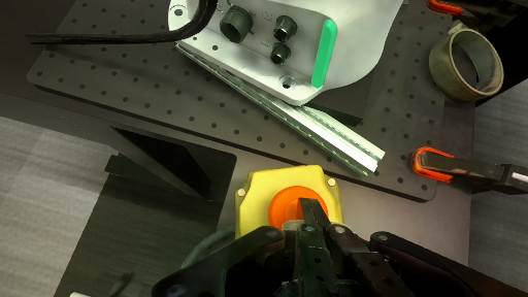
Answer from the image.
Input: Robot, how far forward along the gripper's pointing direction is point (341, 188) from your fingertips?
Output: 0.11 metres
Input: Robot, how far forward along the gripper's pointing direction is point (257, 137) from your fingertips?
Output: 0.12 metres
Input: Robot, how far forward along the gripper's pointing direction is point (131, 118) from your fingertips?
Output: 0.14 metres
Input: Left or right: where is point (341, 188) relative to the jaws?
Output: Right
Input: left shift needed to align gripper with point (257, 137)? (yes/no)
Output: Yes
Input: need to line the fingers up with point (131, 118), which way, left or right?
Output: Left
